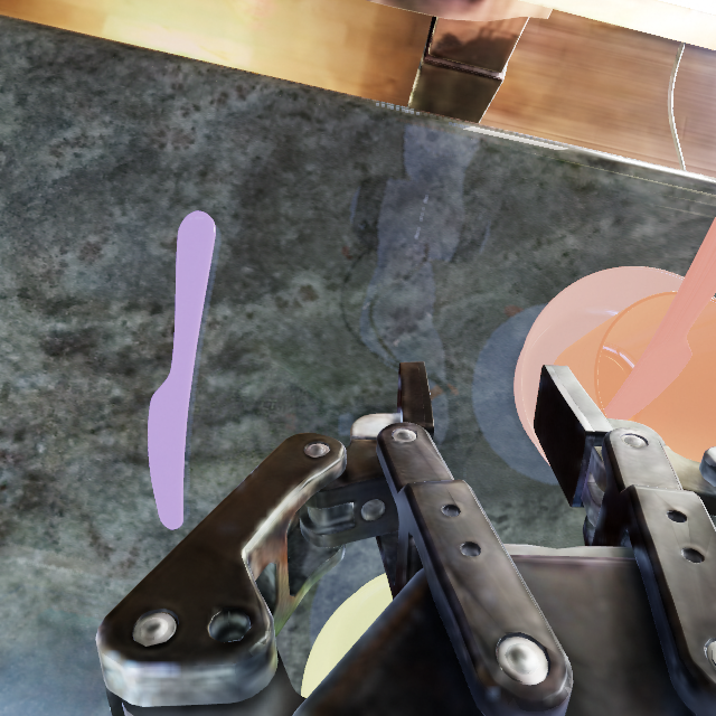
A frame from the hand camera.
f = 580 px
Depth to the purple knife at [194, 254], please. No need to be exact.
=> 32 cm
What depth would a depth sensor at the camera report for the red knife at [652, 368]? No need to be exact.
=> 28 cm
If I'm looking through this camera, how far away is point [212, 514]? No need to be exact.
=> 10 cm
Give me the range from the camera to point [198, 661]. No need to be exact.
=> 7 cm
distance from point [253, 665] to the red knife at [652, 368]? No need to be exact.
=> 26 cm
